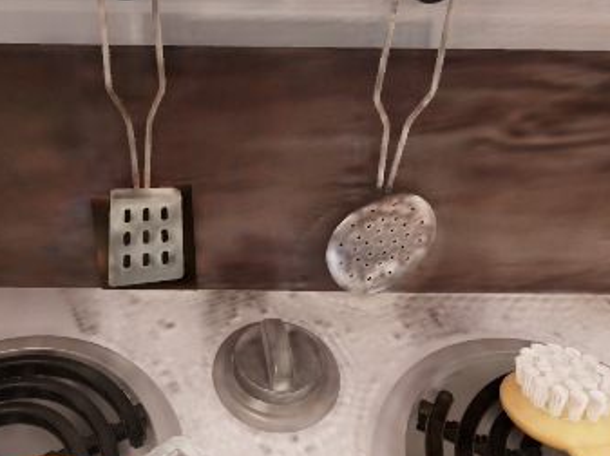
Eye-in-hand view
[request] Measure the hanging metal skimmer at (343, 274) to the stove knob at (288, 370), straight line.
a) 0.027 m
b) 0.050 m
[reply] b) 0.050 m
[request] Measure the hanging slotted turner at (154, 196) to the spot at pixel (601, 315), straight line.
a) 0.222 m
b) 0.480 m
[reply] a) 0.222 m
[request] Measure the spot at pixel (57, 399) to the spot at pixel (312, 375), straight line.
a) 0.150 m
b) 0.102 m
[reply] b) 0.102 m
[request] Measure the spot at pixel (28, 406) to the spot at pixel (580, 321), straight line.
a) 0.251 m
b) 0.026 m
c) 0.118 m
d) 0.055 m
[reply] a) 0.251 m
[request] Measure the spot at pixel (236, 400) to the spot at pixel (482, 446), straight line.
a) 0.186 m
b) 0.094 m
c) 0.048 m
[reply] b) 0.094 m
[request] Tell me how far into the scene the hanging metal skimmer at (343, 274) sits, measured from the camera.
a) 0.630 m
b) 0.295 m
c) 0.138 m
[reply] b) 0.295 m
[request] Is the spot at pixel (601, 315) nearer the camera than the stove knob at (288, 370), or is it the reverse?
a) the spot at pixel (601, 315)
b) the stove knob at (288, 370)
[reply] b) the stove knob at (288, 370)
